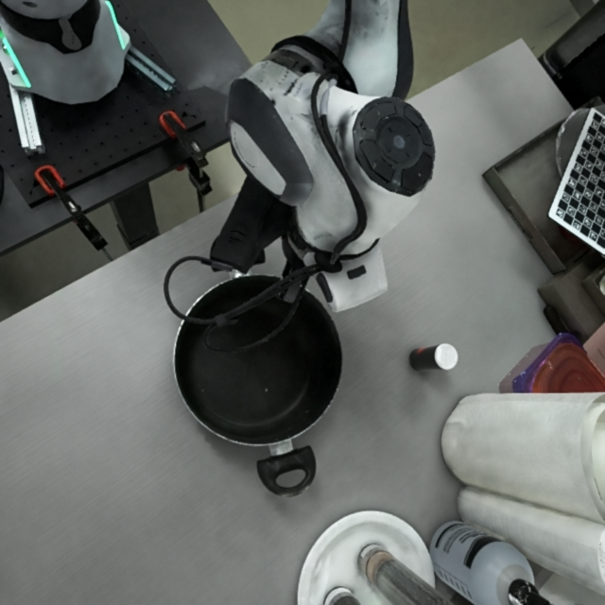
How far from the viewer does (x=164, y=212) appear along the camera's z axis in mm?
1654

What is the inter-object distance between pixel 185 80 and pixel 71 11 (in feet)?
0.776

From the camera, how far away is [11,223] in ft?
2.084

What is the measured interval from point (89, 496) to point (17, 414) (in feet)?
0.509

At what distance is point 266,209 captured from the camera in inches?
17.75

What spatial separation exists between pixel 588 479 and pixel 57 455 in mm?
694

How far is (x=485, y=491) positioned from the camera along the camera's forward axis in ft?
2.310

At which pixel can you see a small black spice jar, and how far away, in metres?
(418, 360), 0.750 metres

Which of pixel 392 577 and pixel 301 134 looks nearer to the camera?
pixel 301 134

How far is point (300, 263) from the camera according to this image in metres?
0.479

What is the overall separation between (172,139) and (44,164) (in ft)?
0.631

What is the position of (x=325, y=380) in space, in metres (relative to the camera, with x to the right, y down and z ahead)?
(0.037, 0.124, 0.696)

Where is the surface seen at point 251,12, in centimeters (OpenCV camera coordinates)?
(-22.3, -127.6, 192.5)

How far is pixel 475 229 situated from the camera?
0.875 meters

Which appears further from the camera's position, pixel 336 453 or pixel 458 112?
pixel 458 112

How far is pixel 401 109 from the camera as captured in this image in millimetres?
306

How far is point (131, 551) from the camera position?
0.621 meters

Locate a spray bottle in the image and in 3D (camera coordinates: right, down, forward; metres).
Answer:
(491,566), at (0.259, 0.363, 0.601)

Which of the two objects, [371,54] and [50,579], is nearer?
[371,54]
